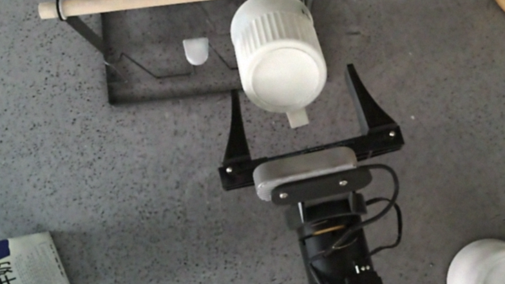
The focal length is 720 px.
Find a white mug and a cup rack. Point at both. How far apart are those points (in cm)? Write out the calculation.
White mug: at (287, 62), depth ≈ 63.1 cm
Cup rack: at (117, 2), depth ≈ 61.9 cm
Difference in the image plane ≈ 15.4 cm
Depth difference = 63.1 - 61.9 = 1.2 cm
Distance = √(difference in the image plane² + depth difference²) = √(15.4² + 1.2²) = 15.4 cm
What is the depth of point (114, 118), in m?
0.78
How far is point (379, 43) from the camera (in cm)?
80.2
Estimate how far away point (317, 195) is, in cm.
55.3
